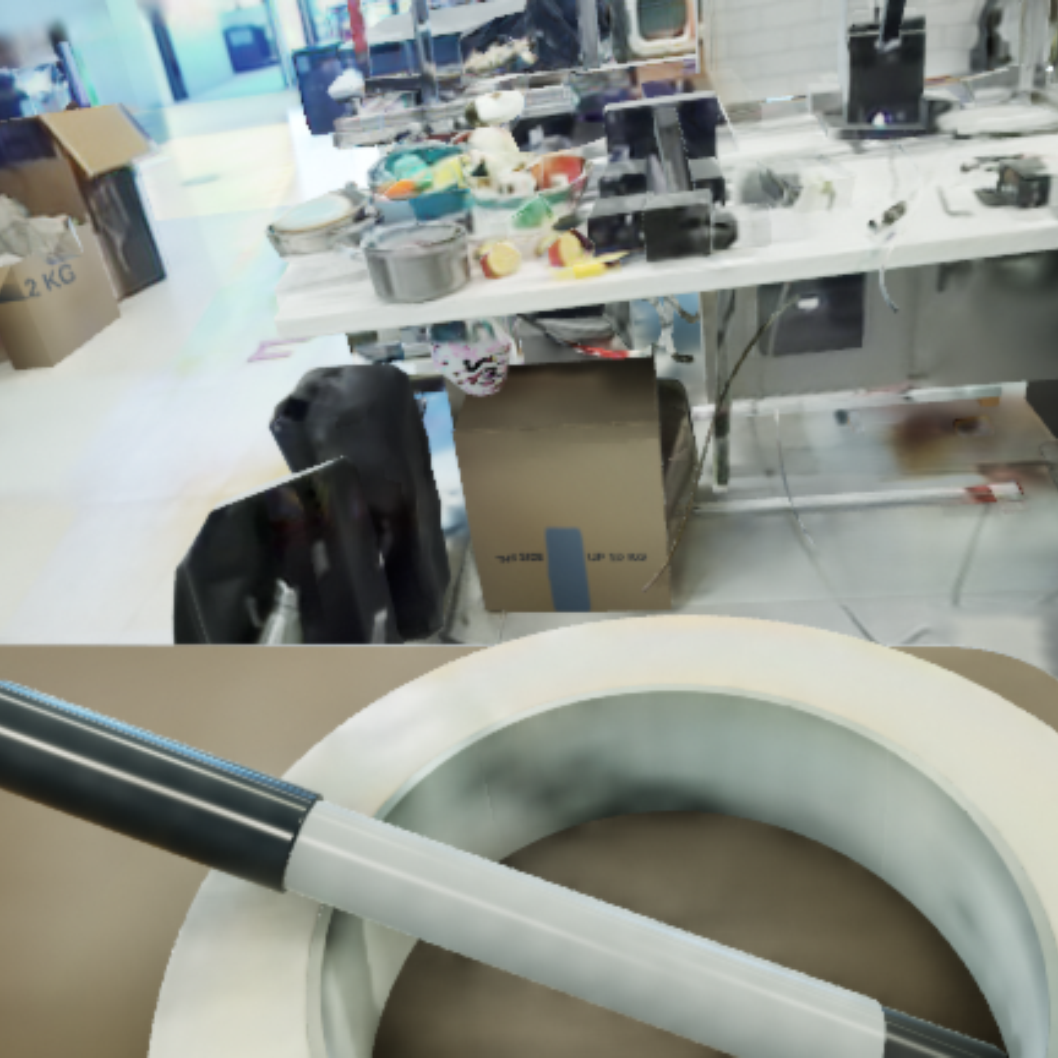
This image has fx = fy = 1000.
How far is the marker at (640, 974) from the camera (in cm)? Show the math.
Physical span ≈ 1.0 cm
Edge pixels: (626, 1016), (659, 923)
Apparent span = √((659 - 626)² + (1016 - 923)²) = 99 px
Depth = focal length · physical span / apparent span = 1000 · 1.0 / 99 = 10.1 cm
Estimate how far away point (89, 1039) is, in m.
0.136
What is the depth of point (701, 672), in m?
0.145
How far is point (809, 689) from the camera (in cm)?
13.9
